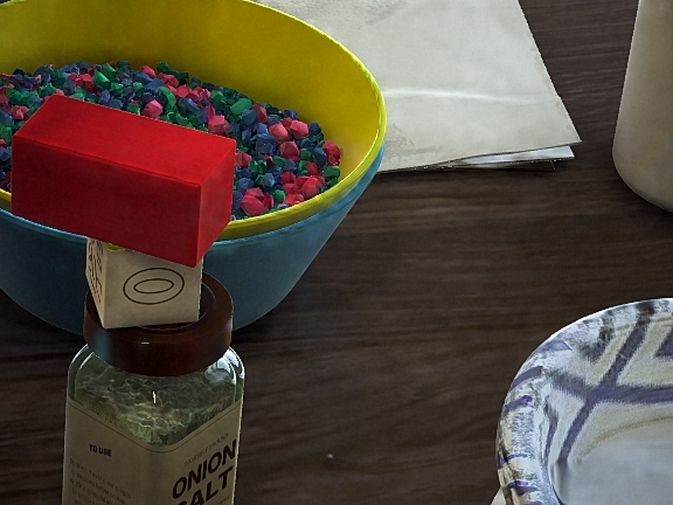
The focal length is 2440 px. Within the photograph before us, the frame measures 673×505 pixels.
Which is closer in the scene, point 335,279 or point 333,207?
point 333,207

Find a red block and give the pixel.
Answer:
(139, 198)

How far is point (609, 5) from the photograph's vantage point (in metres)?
1.160

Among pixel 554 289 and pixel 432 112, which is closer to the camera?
pixel 554 289

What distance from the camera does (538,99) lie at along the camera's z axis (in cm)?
105.8

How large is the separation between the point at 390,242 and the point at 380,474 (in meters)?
0.146

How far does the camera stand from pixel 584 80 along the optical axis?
1.098m

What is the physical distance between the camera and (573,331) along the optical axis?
744 millimetres

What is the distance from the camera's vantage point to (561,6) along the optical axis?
1.155 m

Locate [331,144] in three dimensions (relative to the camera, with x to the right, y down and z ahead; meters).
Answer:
(-0.002, -0.041, 0.929)

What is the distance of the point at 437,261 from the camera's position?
0.966m

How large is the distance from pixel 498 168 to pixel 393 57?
77mm

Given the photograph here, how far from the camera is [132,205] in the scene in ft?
2.296

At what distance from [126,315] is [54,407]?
151 mm

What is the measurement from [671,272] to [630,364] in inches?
8.84

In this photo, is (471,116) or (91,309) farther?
(471,116)

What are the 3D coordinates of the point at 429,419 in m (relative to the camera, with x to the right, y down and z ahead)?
(0.034, 0.060, 0.882)

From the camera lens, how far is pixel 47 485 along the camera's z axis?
83.1cm
